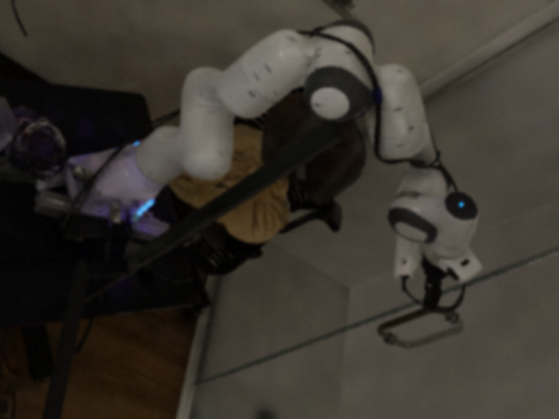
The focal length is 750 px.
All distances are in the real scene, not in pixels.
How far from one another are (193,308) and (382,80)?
5.222 feet

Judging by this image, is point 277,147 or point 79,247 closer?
point 79,247

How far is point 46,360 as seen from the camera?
88.69 inches

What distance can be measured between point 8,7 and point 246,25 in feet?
2.501

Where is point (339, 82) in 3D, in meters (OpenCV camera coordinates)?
(0.101, -0.216, 1.285)

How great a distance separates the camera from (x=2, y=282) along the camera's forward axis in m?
1.546

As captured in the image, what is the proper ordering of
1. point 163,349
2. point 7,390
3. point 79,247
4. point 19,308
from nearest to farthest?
point 19,308
point 79,247
point 7,390
point 163,349

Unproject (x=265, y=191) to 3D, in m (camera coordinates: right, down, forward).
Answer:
(-0.046, -0.058, 2.432)

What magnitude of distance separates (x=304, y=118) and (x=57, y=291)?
100.2 cm

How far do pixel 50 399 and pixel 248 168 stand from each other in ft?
4.337

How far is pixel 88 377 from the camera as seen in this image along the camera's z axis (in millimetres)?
2416

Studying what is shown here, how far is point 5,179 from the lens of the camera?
5.334 ft

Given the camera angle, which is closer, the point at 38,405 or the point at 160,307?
the point at 160,307

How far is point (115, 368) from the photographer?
2494mm

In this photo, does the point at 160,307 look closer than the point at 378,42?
Yes

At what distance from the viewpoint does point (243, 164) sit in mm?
2403

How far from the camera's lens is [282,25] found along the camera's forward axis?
89.86 inches

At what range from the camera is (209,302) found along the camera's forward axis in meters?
2.735

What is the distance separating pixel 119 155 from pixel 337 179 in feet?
2.902

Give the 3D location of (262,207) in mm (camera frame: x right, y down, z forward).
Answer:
(-56, -8, 2427)

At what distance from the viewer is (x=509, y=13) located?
2144 mm

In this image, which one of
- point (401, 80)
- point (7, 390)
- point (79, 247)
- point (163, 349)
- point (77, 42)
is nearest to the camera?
point (401, 80)

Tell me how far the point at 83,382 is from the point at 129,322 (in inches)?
10.99
